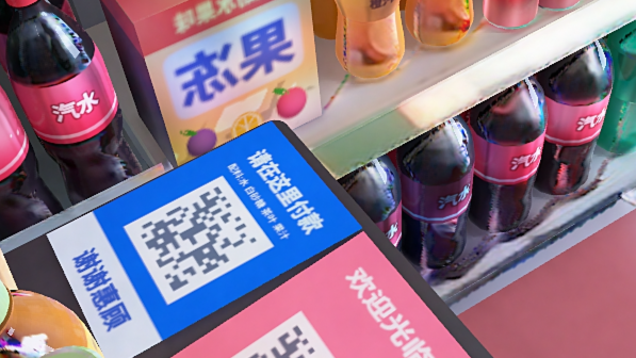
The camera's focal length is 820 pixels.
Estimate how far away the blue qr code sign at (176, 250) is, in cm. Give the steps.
Real size ≈ 18.2 cm
Edges: (78, 302), (319, 176)
Size in pixels = √((319 − 78)² + (302 − 176)²) = 272 px
Distance from the camera = focal length × real size / size in pixels = 820 × 18.2 / 272 = 54.9 cm
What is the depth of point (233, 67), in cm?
82.5
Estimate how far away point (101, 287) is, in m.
0.538
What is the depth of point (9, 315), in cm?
29.2
